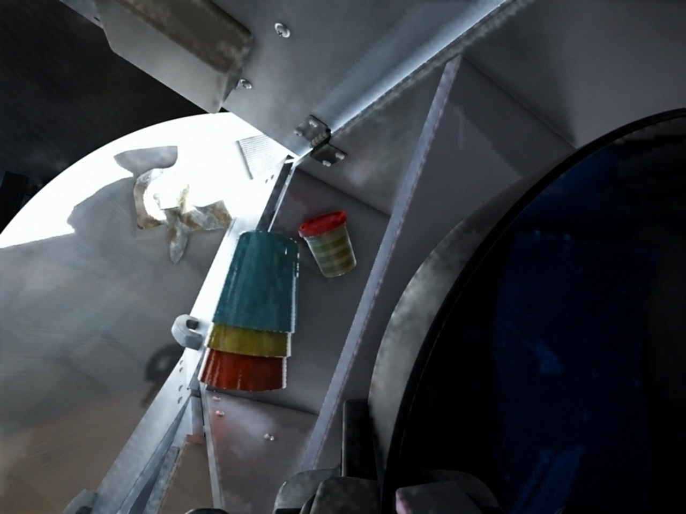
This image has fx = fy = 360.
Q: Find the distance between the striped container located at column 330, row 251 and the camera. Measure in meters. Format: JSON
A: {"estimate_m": 0.349}
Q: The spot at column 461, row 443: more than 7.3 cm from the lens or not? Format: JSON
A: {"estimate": true}
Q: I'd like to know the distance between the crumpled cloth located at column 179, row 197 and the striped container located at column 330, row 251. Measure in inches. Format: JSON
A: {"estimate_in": 14.8}
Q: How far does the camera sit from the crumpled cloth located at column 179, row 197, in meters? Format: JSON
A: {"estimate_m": 0.602}
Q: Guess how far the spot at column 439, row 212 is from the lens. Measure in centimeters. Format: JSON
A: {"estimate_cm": 14.9}
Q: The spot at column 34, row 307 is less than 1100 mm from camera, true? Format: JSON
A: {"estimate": true}
